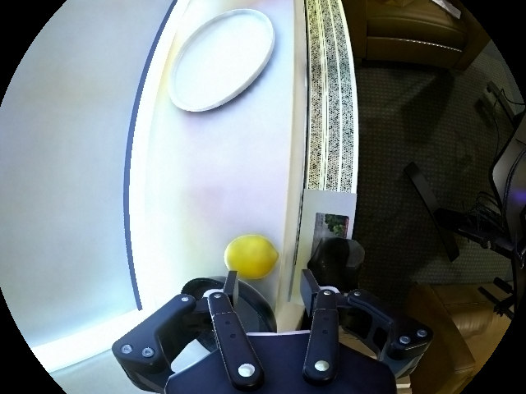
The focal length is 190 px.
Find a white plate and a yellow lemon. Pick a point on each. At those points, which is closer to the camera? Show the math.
White plate: pixel (217, 48), depth ≈ 30.9 cm
Yellow lemon: pixel (256, 262), depth ≈ 23.2 cm
Comparison: 23.2 < 30.9
Closer to the camera: yellow lemon
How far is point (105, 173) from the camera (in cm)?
33.1
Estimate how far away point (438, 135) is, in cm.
70.3
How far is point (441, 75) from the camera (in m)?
0.629
